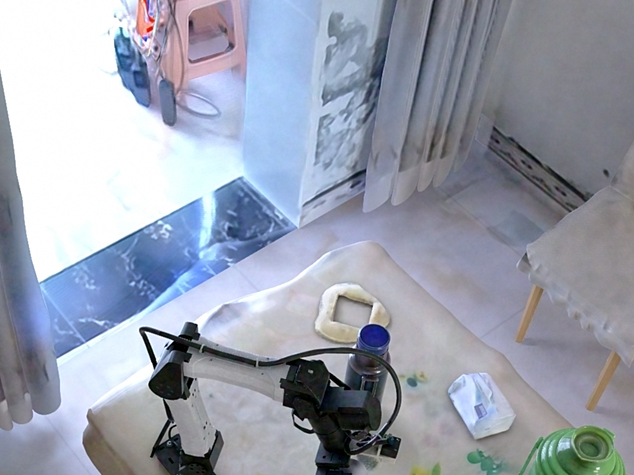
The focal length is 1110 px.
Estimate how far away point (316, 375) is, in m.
1.869
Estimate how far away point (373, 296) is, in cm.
258.2
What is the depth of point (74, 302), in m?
3.546
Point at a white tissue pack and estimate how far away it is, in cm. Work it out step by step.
Pixel: (489, 403)
Edge pixels: (463, 374), (498, 432)
Apparent size = √((498 − 463)² + (432 − 374)²) = 68 px
Actual size ≈ 14.3 cm
Distance = focal length × actual size ÷ apparent size = 1110 × 14.3 ÷ 68 = 233.4 cm
